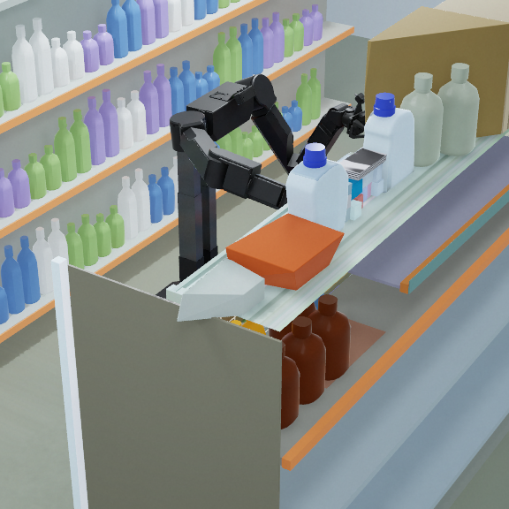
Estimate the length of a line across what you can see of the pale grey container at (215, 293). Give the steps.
Real span ≈ 12.3 cm
Edge pixels: (201, 277), (234, 316)
Apparent span = √((234 - 201)² + (316 - 277)²) = 51 px
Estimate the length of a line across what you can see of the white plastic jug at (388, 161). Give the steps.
Real span ≈ 20.9 cm
Edge pixels: (388, 116), (388, 189)
Apparent span = 189 - 116 = 73 px
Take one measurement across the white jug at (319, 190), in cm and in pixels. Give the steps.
Real span ≈ 16.2 cm
Edge pixels: (309, 220), (330, 160)
Apparent span = √((330 - 309)² + (220 - 160)²) = 64 px
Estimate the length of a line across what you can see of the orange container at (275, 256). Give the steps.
Real span ≈ 22.6 cm
Edge pixels: (243, 237), (327, 266)
Apparent span = √((327 - 243)² + (266 - 237)²) = 89 px
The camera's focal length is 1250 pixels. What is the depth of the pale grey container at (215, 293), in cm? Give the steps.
Distance from the camera = focal length · real span / apparent span = 1250 · 12.3 / 51 = 301.5 cm
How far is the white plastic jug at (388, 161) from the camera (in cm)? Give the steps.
Distance from the camera = focal length · real span / apparent span = 1250 · 20.9 / 73 = 357.9 cm
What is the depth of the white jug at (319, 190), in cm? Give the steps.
Distance from the camera = focal length · real span / apparent span = 1250 · 16.2 / 64 = 316.4 cm
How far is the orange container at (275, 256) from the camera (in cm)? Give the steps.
Distance from the camera = focal length · real span / apparent span = 1250 · 22.6 / 89 = 317.4 cm
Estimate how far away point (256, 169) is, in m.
3.807
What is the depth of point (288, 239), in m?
3.080
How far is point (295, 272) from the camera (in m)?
2.957
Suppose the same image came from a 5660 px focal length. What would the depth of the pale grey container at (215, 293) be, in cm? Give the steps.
Distance from the camera = focal length · real span / apparent span = 5660 · 12.3 / 51 = 1365.1 cm
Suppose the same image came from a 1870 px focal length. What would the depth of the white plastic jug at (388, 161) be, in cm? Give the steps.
Distance from the camera = focal length · real span / apparent span = 1870 · 20.9 / 73 = 535.4 cm
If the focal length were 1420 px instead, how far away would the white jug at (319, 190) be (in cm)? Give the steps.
Distance from the camera = focal length · real span / apparent span = 1420 · 16.2 / 64 = 359.4 cm
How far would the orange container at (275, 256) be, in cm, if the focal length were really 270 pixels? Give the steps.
Distance from the camera = focal length · real span / apparent span = 270 · 22.6 / 89 = 68.6 cm
